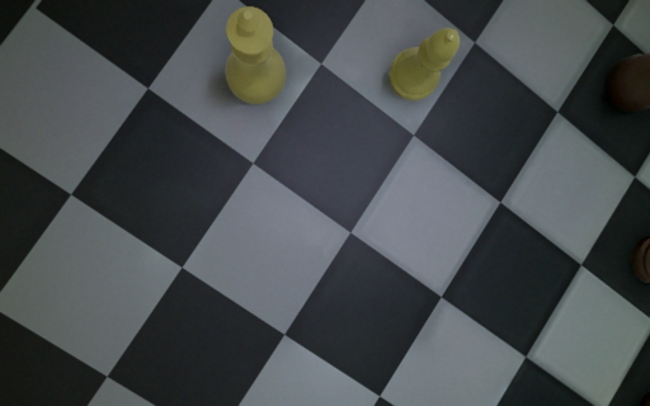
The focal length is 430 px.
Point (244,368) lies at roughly 0.129 meters from the camera.
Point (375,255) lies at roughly 0.135 meters from the camera.
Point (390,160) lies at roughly 0.136 meters from the camera.
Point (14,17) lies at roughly 0.118 meters from the camera.
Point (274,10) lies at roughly 0.129 meters from the camera.
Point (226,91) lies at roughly 0.127 meters from the camera.
